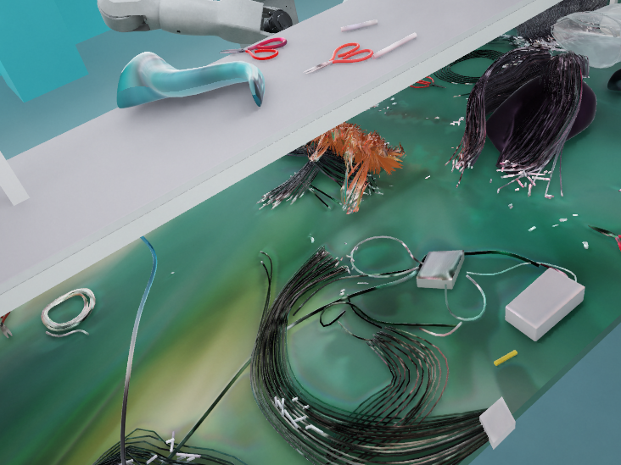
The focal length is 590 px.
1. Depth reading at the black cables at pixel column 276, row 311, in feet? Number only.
4.2
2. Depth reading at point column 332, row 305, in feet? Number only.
4.1
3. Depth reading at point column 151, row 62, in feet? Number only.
3.4
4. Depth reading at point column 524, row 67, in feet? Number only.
5.5
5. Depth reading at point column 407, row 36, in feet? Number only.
3.6
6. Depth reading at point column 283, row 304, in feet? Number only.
4.2
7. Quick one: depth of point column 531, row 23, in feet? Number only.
6.9
